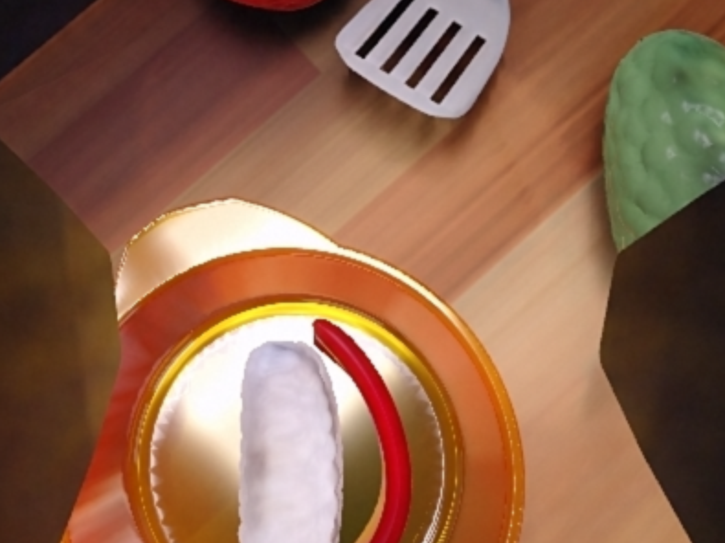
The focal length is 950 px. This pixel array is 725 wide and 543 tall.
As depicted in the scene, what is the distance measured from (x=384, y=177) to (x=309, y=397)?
62 millimetres

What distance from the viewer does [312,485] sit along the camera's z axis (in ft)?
0.567

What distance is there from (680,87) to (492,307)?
6.1 cm

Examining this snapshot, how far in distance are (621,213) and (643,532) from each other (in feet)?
0.226

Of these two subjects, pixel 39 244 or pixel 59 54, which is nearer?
pixel 39 244

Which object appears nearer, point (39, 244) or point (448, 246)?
point (39, 244)

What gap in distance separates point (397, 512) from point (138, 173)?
0.318 feet

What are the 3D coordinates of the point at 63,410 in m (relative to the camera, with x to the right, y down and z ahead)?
(-0.022, 0.010, 0.069)

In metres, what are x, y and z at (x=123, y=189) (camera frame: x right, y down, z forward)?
(-0.055, -0.019, 0.214)

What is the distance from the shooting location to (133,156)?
0.215 meters

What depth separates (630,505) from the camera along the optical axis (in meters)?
0.205

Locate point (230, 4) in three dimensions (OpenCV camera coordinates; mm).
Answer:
(-31, -63, 220)

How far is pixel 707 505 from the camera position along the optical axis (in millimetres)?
69

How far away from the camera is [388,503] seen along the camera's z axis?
17.3 centimetres

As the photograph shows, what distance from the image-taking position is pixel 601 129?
0.709 feet

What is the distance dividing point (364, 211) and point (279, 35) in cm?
4.6

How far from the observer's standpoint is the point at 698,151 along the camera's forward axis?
0.175 metres

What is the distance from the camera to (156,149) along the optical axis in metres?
0.215

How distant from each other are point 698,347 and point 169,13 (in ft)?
0.584

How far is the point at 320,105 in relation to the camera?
0.711 feet
